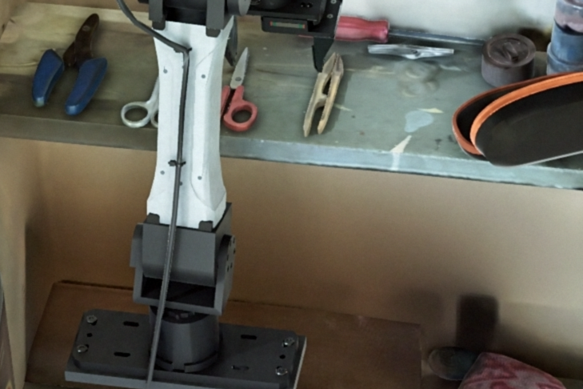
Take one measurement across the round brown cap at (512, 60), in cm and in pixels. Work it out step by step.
Actual size ≈ 5.3 cm
Opposite edges: (482, 60), (534, 60)
Apparent size = 534 - 482 = 52 px
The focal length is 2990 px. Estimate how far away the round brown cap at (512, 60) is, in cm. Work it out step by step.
Distance from the camera = focal length · actual size / apparent size = 2990 · 5.3 / 52 = 304.8 cm
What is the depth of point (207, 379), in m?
2.705
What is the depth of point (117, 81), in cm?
304.6
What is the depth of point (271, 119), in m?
2.992
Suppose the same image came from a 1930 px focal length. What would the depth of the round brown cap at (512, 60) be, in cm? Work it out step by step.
Distance from the camera = focal length · actual size / apparent size = 1930 · 5.3 / 52 = 196.7 cm
